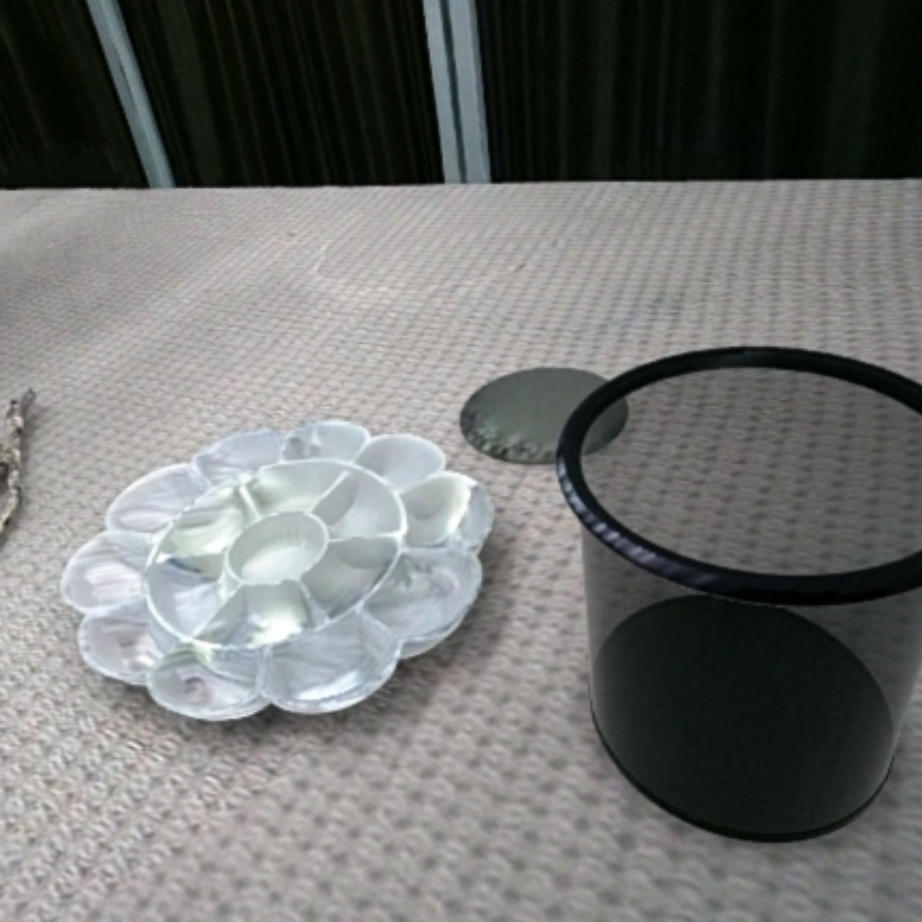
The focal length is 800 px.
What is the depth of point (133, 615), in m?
0.30
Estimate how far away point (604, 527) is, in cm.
17.1
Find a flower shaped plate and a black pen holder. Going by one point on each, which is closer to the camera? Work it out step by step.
Flower shaped plate: at (212, 555), depth: about 31.8 cm
Black pen holder: at (694, 501), depth: about 24.5 cm
Comparison: 24.5 < 31.8
Answer: black pen holder
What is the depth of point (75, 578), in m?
0.32
